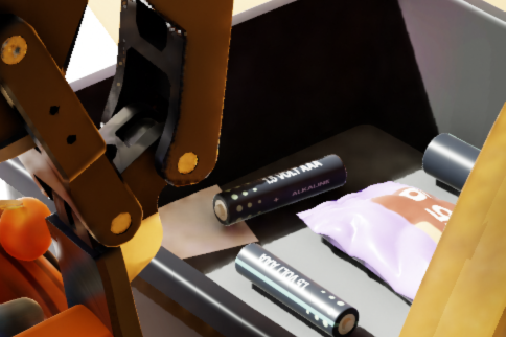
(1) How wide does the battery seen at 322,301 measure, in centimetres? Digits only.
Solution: 1.0
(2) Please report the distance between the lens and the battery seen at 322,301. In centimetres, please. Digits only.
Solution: 74.4
